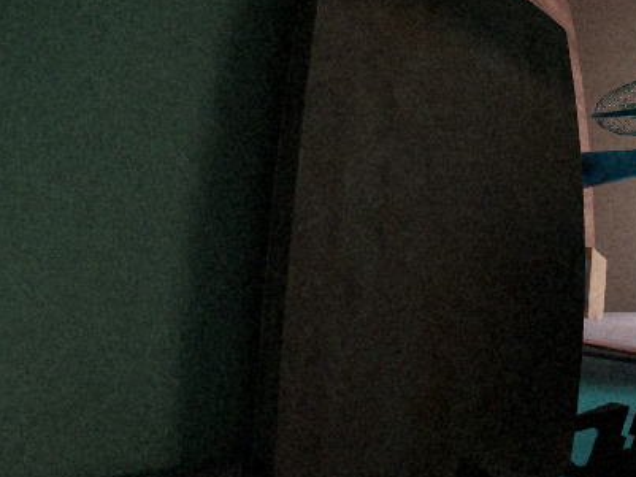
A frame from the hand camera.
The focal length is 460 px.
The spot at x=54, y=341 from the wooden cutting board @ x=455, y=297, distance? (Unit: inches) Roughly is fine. 6 inches
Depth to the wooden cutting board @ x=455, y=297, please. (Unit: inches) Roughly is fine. 7 inches
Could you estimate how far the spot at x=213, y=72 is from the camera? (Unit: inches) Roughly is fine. 6 inches
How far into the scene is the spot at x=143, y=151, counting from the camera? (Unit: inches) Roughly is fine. 5 inches
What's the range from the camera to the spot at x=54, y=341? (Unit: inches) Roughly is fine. 4 inches
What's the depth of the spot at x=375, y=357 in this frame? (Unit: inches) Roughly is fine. 6 inches
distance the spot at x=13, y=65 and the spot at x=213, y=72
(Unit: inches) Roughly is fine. 3 inches
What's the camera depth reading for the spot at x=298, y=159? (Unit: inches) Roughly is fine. 6 inches
